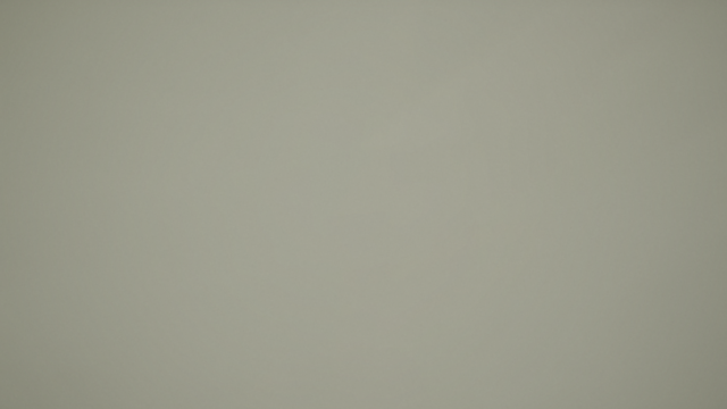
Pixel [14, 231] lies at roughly 65.5 centimeters from the camera.
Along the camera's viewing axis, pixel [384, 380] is 67.9 centimeters out.
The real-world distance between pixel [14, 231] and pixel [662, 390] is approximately 16.9 centimeters.
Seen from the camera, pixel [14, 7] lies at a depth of 62.0 centimeters.
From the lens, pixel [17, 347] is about 67.5 centimeters away.
